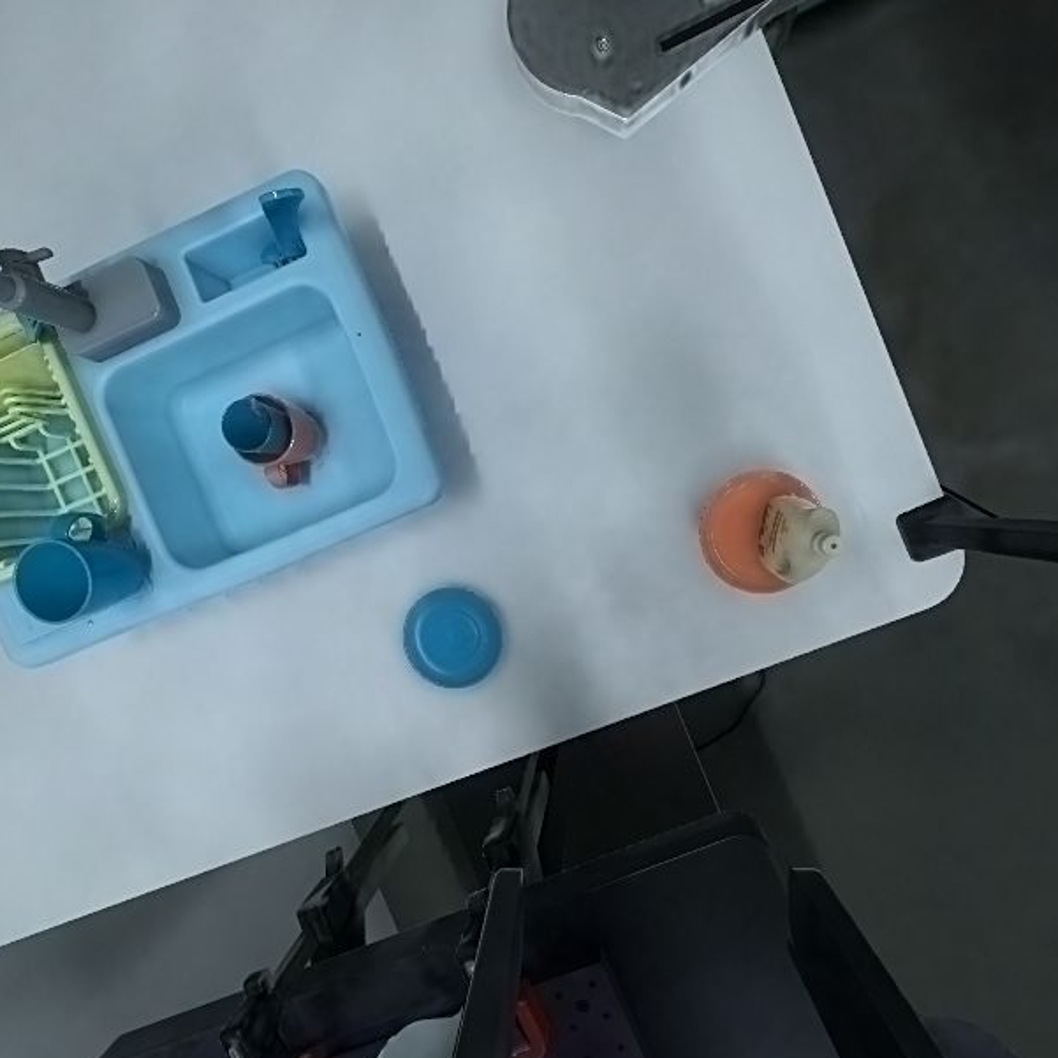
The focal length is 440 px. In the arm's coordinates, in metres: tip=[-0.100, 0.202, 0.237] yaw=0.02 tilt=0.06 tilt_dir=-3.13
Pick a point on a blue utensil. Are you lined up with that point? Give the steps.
Blue utensil: at (282, 212)
Spot straight below the gripper: (613, 597)
Offset right in the image ≈ -0.235 m
Offset up in the image ≈ 0.297 m
Image right, in the arm's axes = (cos(yaw), sin(yaw)) = (cos(0.02), sin(0.02)) = (1.000, 0.020)
Image up, in the arm's axes = (-sin(yaw), cos(yaw)) = (-0.020, 1.000)
Move = offset right × image right + offset up × image up = -0.235 × (1.000, 0.020) + 0.297 × (-0.020, 1.000) = (-0.241, 0.292) m
Goal = tip + move = (-0.100, 0.202) + (-0.241, 0.292) = (-0.341, 0.494) m
Distance to move = √((-0.241)² + 0.292²) = 0.379 m
Lined up (within 0.02 m)? 0.379 ≥ 0.02, so no
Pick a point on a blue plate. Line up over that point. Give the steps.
Blue plate: at (456, 653)
Spot straight below the gripper: (613, 597)
Offset right in the image ≈ -0.153 m
Offset up in the image ≈ -0.057 m
Image right, in the arm's axes = (cos(yaw), sin(yaw)) = (cos(0.02), sin(0.02)) = (1.000, 0.020)
Image up, in the arm's axes = (-sin(yaw), cos(yaw)) = (-0.020, 1.000)
Move = offset right × image right + offset up × image up = -0.153 × (1.000, 0.020) + (-0.057) × (-0.020, 1.000) = (-0.152, -0.060) m
Goal = tip + move = (-0.100, 0.202) + (-0.152, -0.060) = (-0.252, 0.142) m
Distance to move = √((-0.152)² + (-0.060)²) = 0.163 m
Already lined up (within 0.02 m)? 0.163 ≥ 0.02, so no
